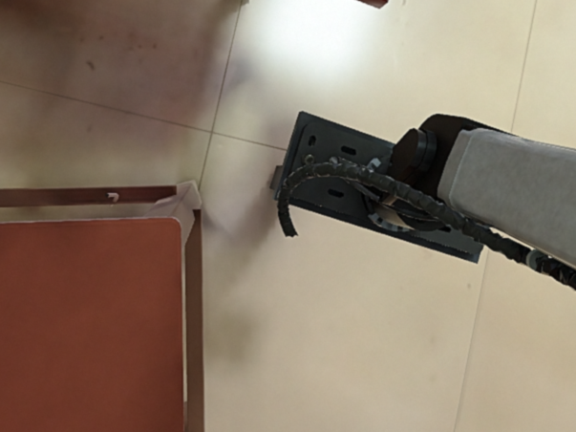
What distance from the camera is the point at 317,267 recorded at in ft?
3.261

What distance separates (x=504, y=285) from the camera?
1.079 meters

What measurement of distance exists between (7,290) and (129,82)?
0.472 meters

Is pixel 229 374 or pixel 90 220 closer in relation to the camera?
pixel 90 220

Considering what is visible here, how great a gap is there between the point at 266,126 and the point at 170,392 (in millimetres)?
520

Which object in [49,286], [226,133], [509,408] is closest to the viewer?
[49,286]

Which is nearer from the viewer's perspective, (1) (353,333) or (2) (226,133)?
(2) (226,133)

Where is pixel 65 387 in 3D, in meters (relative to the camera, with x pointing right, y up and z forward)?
(-0.234, -0.178, 0.562)

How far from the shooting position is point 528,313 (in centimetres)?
109.5

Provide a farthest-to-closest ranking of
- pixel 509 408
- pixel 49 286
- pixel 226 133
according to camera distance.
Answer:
pixel 509 408 > pixel 226 133 > pixel 49 286

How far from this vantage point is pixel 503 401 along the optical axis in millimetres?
1098

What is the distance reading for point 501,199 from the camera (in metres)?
0.282

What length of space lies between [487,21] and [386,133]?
1.050 feet

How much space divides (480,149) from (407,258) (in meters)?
0.744

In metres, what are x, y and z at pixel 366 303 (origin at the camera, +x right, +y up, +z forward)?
(0.151, -0.164, 1.020)

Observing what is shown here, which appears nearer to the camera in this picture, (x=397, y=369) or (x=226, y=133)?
(x=226, y=133)

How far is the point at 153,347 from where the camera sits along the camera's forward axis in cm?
57.7

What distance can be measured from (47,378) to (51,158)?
1.467 feet

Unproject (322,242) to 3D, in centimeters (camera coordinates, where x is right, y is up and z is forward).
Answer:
(6.5, -4.7, 99.2)

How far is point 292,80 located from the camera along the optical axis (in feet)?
3.132

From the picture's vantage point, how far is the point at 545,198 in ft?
0.819

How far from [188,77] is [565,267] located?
0.777 metres

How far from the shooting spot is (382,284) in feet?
3.359
